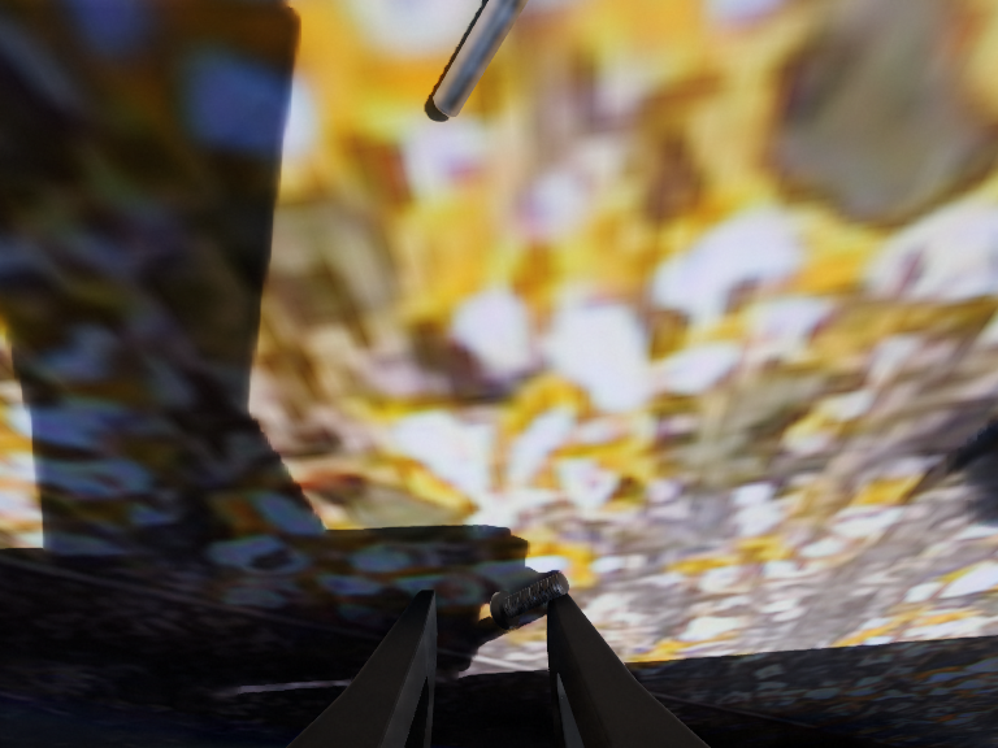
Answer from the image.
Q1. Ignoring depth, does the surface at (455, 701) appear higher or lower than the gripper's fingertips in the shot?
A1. lower

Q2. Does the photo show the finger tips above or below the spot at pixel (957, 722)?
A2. above

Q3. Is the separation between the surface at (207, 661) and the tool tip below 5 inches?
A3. yep

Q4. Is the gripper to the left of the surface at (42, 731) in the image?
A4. nope

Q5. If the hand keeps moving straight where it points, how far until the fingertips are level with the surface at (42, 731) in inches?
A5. 1.4 inches

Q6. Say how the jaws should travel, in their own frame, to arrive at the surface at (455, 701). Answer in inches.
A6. 0.4 inches to the left, then 2.6 inches down, then 1.2 inches forward

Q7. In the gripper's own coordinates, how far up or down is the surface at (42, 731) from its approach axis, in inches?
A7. 3.2 inches down

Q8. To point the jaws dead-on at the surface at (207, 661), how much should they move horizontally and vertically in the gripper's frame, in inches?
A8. 2.7 inches to the left, then 1.0 inches down

